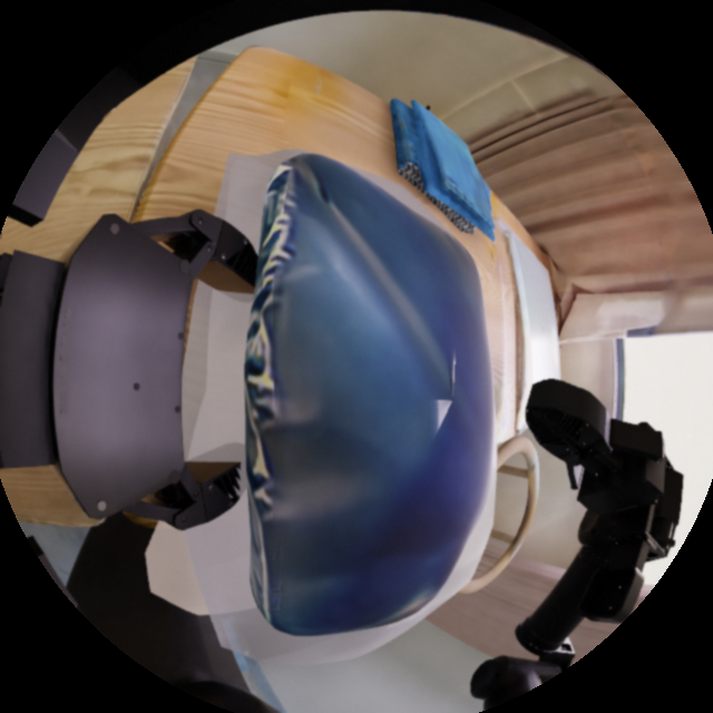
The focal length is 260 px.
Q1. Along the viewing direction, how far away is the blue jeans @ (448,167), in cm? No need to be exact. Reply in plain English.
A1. The blue jeans @ (448,167) lies at roughly 27 cm from the camera.

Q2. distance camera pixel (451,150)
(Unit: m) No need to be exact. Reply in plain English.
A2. The z-distance from the camera to pixel (451,150) is 0.30 m.

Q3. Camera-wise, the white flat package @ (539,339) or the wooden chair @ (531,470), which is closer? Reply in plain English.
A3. Comparing the white flat package @ (539,339) with the wooden chair @ (531,470), the nearer to the camera is the white flat package.

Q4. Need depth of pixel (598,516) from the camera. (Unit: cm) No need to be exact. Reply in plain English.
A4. In this image, the depth of pixel (598,516) is roughly 17 cm.

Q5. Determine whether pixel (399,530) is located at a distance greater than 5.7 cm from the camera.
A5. Yes

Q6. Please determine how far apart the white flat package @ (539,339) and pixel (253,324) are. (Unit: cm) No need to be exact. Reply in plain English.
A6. The direct distance between the white flat package @ (539,339) and pixel (253,324) works out to 62 cm.

